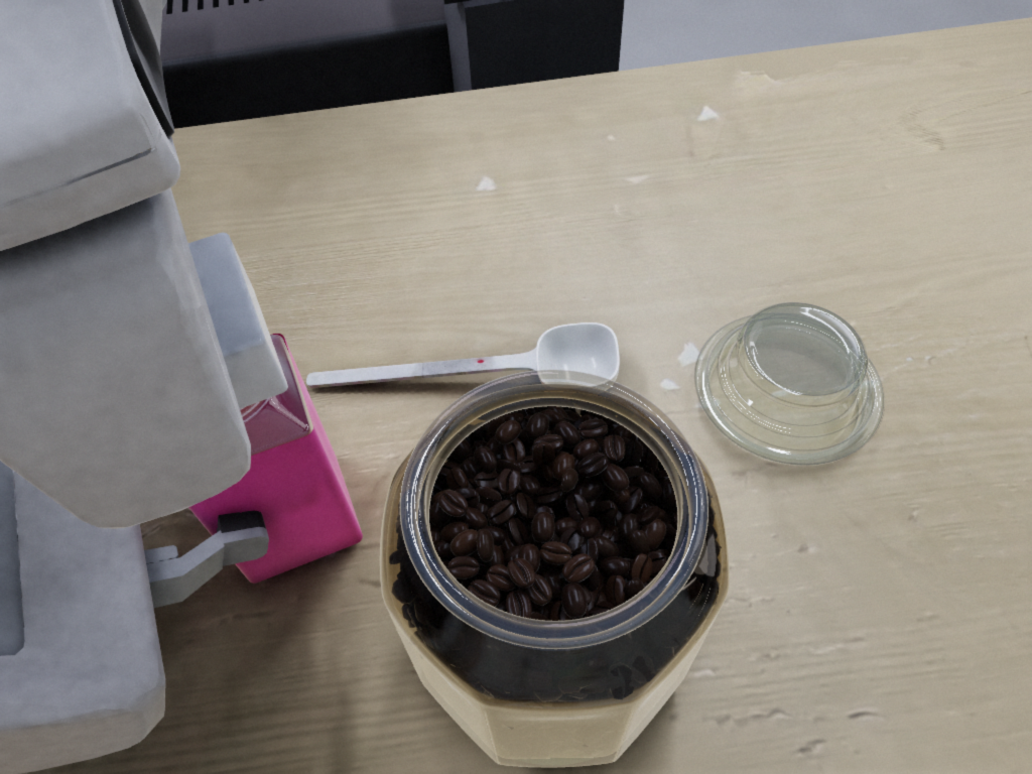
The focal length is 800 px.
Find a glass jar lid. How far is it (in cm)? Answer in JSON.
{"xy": [809, 366], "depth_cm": 38.7}
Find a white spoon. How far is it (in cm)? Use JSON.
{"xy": [598, 339], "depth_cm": 43.9}
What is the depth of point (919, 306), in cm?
46.3
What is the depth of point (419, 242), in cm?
50.5
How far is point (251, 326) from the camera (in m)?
0.262
